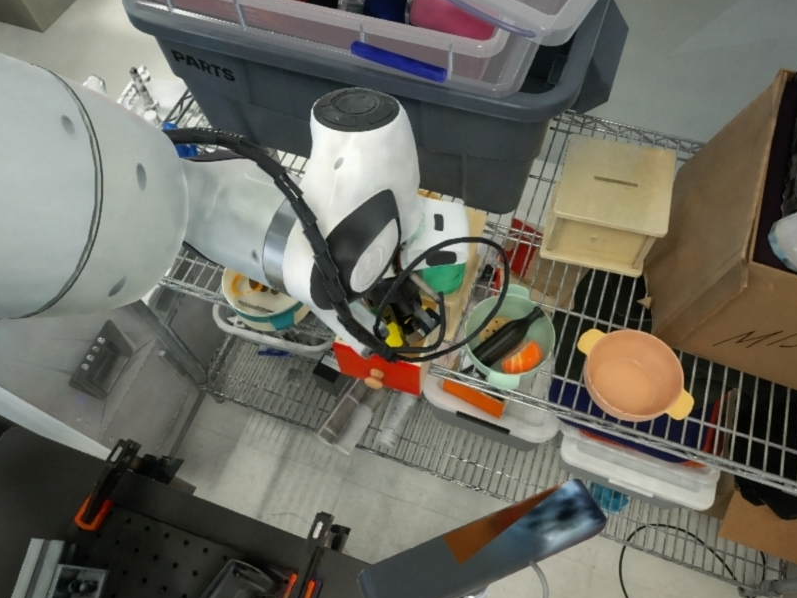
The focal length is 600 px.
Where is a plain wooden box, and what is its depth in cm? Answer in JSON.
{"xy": [631, 209], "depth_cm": 80.1}
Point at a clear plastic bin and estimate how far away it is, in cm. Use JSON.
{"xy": [367, 33], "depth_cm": 70.2}
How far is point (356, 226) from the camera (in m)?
0.457
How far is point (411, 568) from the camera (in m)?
0.382
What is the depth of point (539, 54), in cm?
101.8
